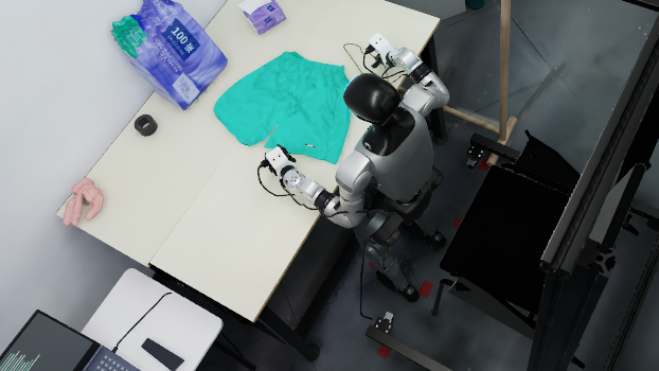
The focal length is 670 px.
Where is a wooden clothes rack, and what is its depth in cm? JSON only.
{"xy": [509, 126], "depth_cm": 298.4}
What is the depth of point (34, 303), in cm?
224.9
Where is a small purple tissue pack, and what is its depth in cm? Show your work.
Pixel: (257, 11)
Edge pixels: (249, 21), (275, 2)
Size in pixels = sqrt((275 - 249)^2 + (21 - 2)^2) = 32 px
Physical size ≈ 11.6 cm
Distance from the camera = focal length * physical size / size in pixels = 670 * 11.6 / 32 = 242.9 cm
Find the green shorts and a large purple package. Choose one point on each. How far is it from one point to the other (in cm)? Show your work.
Green shorts: at (300, 113), depth ≈ 223.9 cm
Large purple package: at (171, 46), depth ≈ 220.0 cm
Offset across the image ≈ 47.1 cm
Depth offset = 223.9 - 220.0 = 3.9 cm
Straight-line distance = sqrt(offset across the image^2 + depth offset^2) = sqrt(47.1^2 + 3.9^2) = 47.3 cm
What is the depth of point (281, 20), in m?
2.45
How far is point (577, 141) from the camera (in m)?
2.95
